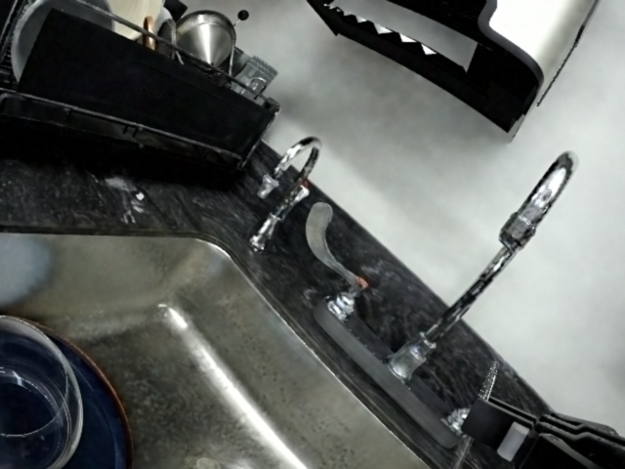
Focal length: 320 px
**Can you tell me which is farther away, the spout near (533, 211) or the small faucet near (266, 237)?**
small faucet

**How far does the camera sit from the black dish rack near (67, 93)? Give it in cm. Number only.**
22.8

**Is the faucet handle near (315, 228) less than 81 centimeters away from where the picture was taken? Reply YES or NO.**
YES

